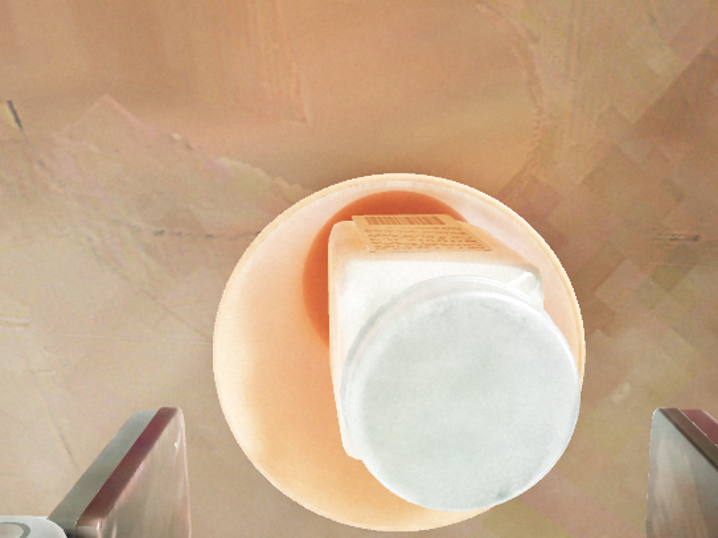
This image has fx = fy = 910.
Operator: Camera distance of the surface at (95, 113)? [centimeters] Return JSON.
Robot: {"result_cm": 25.4}
Operator: Aligning with the surface at (582, 116). Lateral correction? Vertical correction? [centimeters] Return JSON. Use signs: + is right and up.
Robot: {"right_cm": 5.0, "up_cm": 4.6}
Operator: how much to nudge the hand left or right for the surface at (95, 113)
[centimeters] Return JSON. Positive means right.
Robot: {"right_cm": -8.6}
